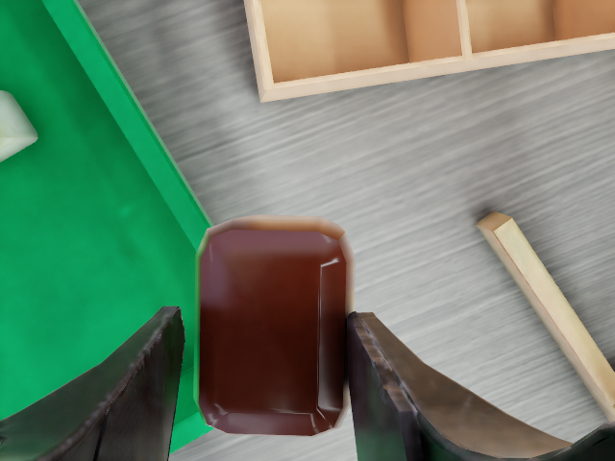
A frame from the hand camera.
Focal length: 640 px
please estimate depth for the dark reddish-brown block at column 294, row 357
14.3cm or so.
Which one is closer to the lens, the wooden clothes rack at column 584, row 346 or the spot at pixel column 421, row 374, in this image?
I'd say the spot at pixel column 421, row 374.
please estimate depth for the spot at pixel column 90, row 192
The spot at pixel column 90, row 192 sits about 32.9cm away.
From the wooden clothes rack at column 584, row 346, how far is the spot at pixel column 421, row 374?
roughly 27.8cm
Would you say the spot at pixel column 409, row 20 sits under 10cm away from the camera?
no
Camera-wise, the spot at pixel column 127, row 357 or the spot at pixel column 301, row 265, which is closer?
the spot at pixel column 127, row 357
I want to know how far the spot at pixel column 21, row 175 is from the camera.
32.4cm, roughly.
